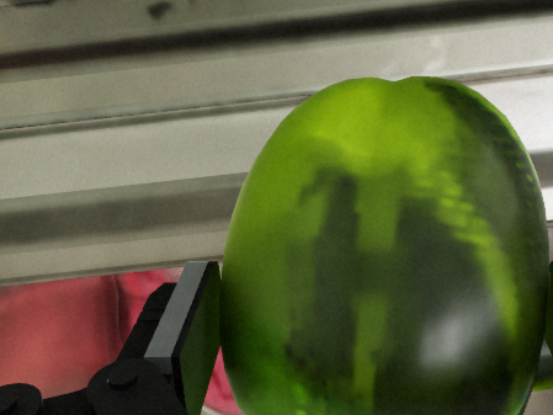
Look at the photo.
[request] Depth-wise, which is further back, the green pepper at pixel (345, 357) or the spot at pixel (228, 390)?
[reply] That would be the spot at pixel (228, 390).
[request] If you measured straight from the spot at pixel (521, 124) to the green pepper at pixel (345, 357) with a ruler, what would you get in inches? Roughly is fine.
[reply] Approximately 7 inches.
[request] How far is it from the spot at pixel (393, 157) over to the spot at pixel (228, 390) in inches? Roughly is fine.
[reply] Roughly 16 inches.
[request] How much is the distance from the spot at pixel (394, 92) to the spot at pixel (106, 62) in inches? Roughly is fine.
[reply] About 7 inches apart.
